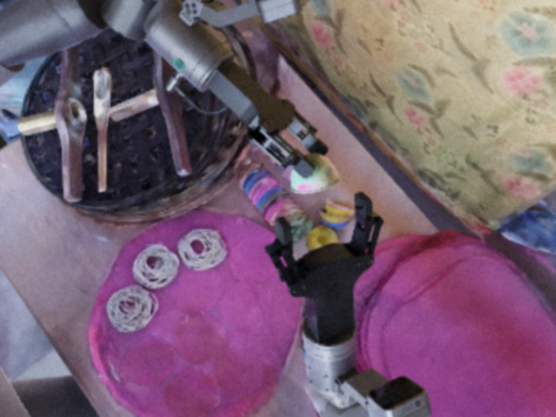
(1) How far back from the lens is point (417, 345), in m?
Solution: 0.876 m.
(2) Compute the depth of the small green container at (315, 180) in camera coordinates. (in m)
Solution: 0.580 m.
(3) Report the depth value at the woven tray at (240, 130). (in m)
Solution: 0.910 m.
